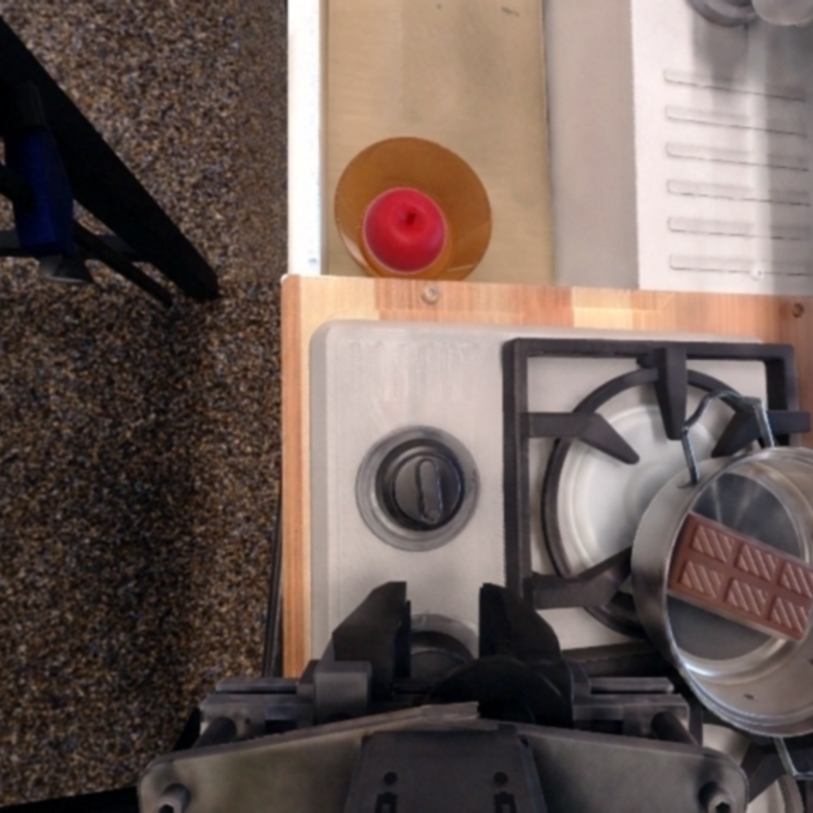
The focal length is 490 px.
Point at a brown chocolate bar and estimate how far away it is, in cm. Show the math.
Location: (748, 577)
Opposite edges: (727, 618), (758, 540)
Apparent size = √((758 - 727)² + (618 - 540)²) = 84 px
Physical size ≈ 3.2 cm
Distance = focal length · physical size / apparent size = 490 · 3.2 / 84 = 18.7 cm
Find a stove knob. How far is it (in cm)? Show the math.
Location: (417, 474)
Opposite edges: (421, 437), (421, 532)
Apparent size = 532 - 437 = 95 px
Physical size ≈ 3.5 cm
Distance = focal length · physical size / apparent size = 490 · 3.5 / 95 = 18.1 cm
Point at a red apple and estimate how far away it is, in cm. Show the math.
Location: (391, 226)
Opposite edges: (405, 188), (405, 273)
Apparent size = 273 - 188 = 85 px
Physical size ≈ 4.4 cm
Distance = focal length · physical size / apparent size = 490 · 4.4 / 85 = 25.4 cm
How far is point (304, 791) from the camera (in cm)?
8.1
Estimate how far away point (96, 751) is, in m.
0.64
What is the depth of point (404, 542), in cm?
19.0
